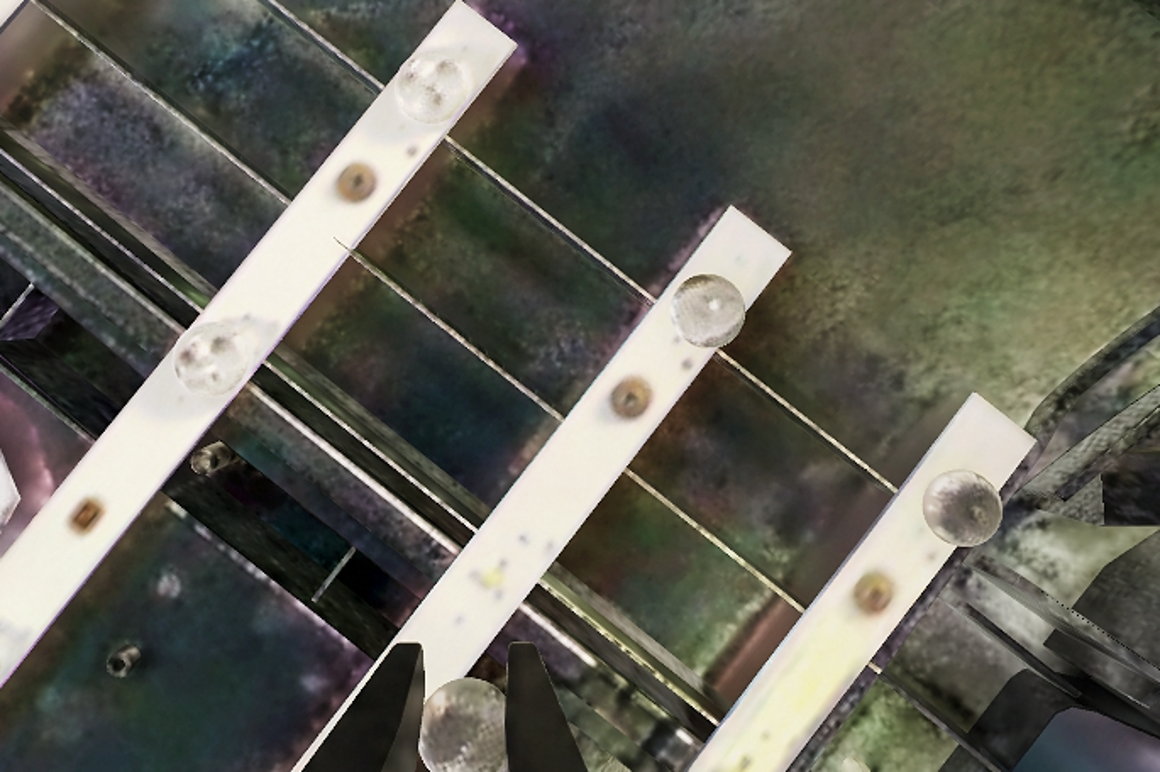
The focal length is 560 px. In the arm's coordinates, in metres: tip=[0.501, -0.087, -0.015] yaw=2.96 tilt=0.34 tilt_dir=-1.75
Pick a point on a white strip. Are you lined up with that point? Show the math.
White strip: pixel (818, 671)
Spot straight below the gripper: (480, 574)
Error right in the picture ≈ 0.072 m
Error up in the picture ≈ -0.020 m
Picture right, in the arm's axes = (cos(yaw), sin(yaw)) = (cos(2.96), sin(2.96)) = (-0.984, 0.181)
Picture up, in the arm's axes = (-sin(yaw), cos(yaw)) = (-0.181, -0.984)
Move = error right × picture right + error up × picture up = 0.072 × (-0.984, 0.181) + (-0.020) × (-0.181, -0.984) = (-0.067, 0.033) m
New position = tip + move = (0.501, -0.087) + (-0.067, 0.033) = (0.434, -0.054) m
Distance to move = √((-0.067)² + 0.033²) = 0.075 m
Lined up (within 0.02 m)? 0.075 ≥ 0.02, so no
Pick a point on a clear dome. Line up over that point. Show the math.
Clear dome: pixel (967, 518)
Spot straight below the gripper: (480, 574)
Error right in the picture ≈ 0.099 m
Error up in the picture ≈ 0.014 m
Picture right, in the arm's axes = (cos(yaw), sin(yaw)) = (cos(2.96), sin(2.96)) = (-0.984, 0.181)
Picture up, in the arm's axes = (-sin(yaw), cos(yaw)) = (-0.181, -0.984)
Move = error right × picture right + error up × picture up = 0.099 × (-0.984, 0.181) + 0.014 × (-0.181, -0.984) = (-0.100, 0.004) m
New position = tip + move = (0.501, -0.087) + (-0.100, 0.004) = (0.401, -0.083) m
Distance to move = √((-0.100)² + 0.004²) = 0.100 m
Lined up to begin with (within 0.02 m)? 0.100 ≥ 0.02, so no
